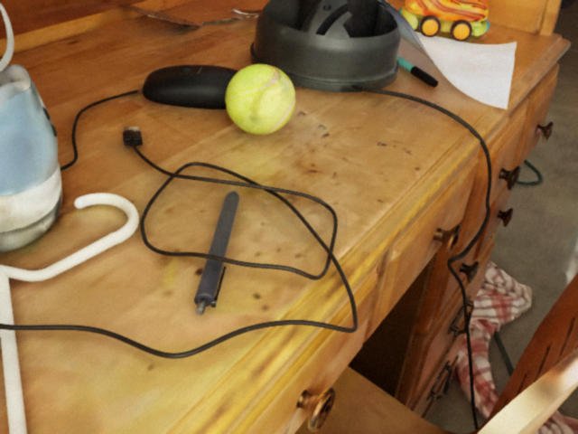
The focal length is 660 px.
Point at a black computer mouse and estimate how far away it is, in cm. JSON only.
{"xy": [212, 94], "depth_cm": 63.2}
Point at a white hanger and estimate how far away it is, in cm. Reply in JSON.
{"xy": [102, 246], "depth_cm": 43.3}
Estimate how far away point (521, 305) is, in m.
1.582
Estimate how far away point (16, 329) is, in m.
0.353
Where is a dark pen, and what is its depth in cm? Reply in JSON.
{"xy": [222, 239], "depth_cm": 44.6}
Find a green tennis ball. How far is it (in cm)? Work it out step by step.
Position in the image: (267, 112)
Opposite edges: (225, 99), (295, 99)
Apparent span = 295 - 225 = 70 px
True span ≈ 6.2 cm
Distance from the camera = focal length · true span / apparent span = 660 · 6.2 / 70 = 58.5 cm
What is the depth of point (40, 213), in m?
0.425
